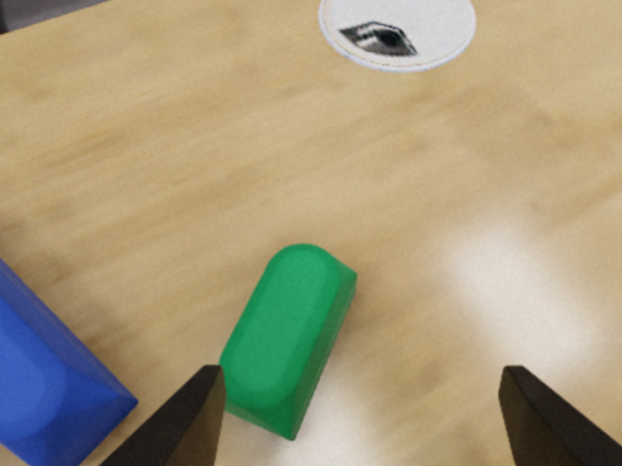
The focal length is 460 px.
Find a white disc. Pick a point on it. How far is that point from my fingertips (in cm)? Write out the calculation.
Where the fingertips would meet: pixel (362, 382), depth: about 11.0 cm
White disc: pixel (421, 5), depth: about 27.8 cm
Forward = object depth - fingertip depth = 27.8 - 11.0 = 16.8 cm
Right of the fingertips: about 4.4 cm
Down from the fingertips: about -17.2 cm
Distance = sqrt(forward^2 + right^2 + down^2) = sqrt(16.8^2 + 4.4^2 + (-17.2)^2) = 24.4 cm
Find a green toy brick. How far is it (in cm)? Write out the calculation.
Location: (284, 347)
Opposite edges: (248, 421), (319, 247)
Span in pixels = sqrt((319 - 248)^2 + (421 - 247)^2) = 188 px
Real span: about 6.1 cm
Distance from the camera = focal length * real span / span in pixels = 460 * 6.1 / 188 = 14.9 cm
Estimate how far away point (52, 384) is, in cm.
14.2
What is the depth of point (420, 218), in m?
0.213
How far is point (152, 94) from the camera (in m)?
0.247
